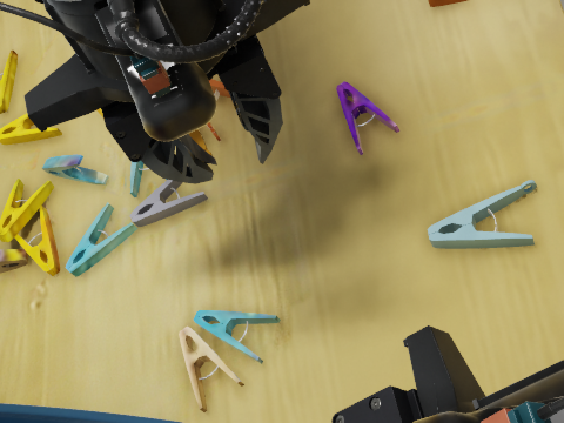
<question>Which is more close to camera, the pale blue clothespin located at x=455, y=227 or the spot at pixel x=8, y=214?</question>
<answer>pale blue clothespin located at x=455, y=227</answer>
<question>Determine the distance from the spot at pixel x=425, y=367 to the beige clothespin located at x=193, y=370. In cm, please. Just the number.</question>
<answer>25.0</answer>
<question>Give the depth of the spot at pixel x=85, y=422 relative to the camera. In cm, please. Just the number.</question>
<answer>57.1</answer>
